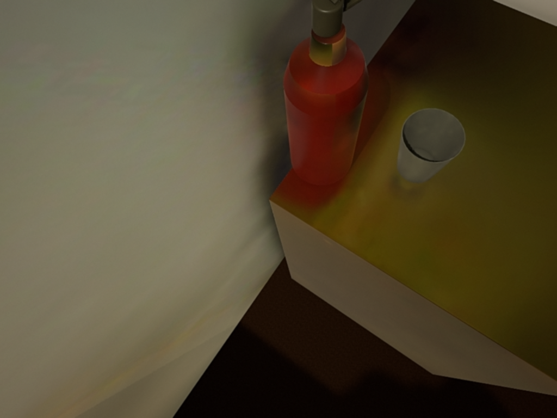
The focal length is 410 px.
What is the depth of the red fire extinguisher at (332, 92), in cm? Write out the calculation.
True size ≈ 7.8 cm
Edges: (283, 92), (367, 92)
Size in pixels = 367 - 283 = 84 px
Distance = focal length * true size / size in pixels = 410 * 7.8 / 84 = 38.1 cm
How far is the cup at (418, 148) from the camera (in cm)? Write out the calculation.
True size ≈ 9.0 cm
Edges: (397, 167), (454, 117)
Size in pixels = sqrt((454 - 397)^2 + (167 - 117)^2) = 76 px
Distance = focal length * true size / size in pixels = 410 * 9.0 / 76 = 48.6 cm
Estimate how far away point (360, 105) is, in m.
0.386
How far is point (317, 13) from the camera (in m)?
0.304
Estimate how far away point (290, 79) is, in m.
0.371
